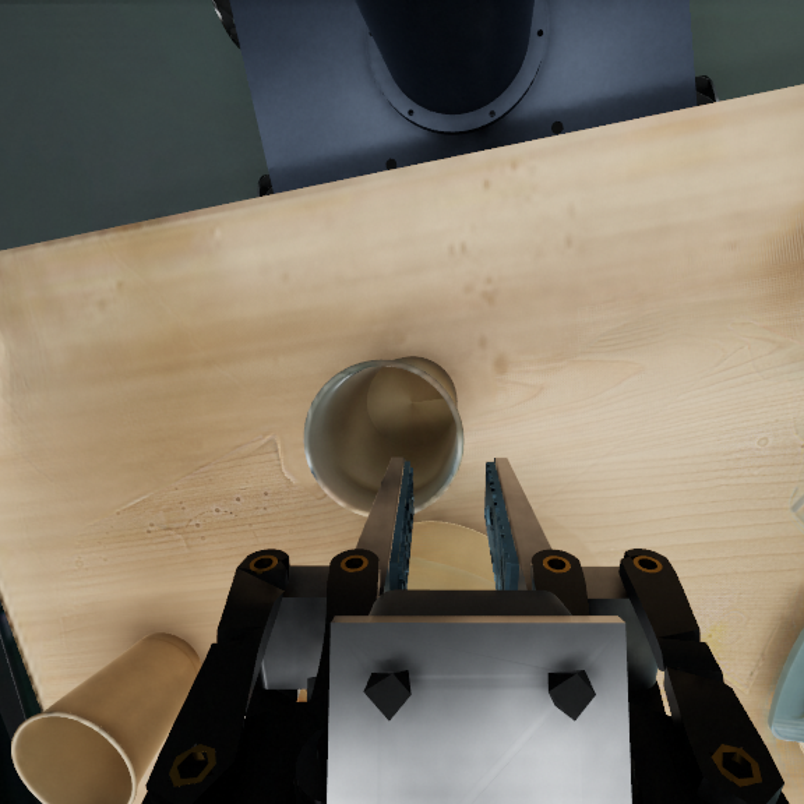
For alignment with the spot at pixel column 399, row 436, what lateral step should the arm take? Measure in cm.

2.7 cm left, roughly.

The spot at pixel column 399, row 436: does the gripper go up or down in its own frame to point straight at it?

The gripper should go down.

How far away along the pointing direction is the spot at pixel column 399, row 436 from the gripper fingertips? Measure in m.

About 0.114 m, forward only.

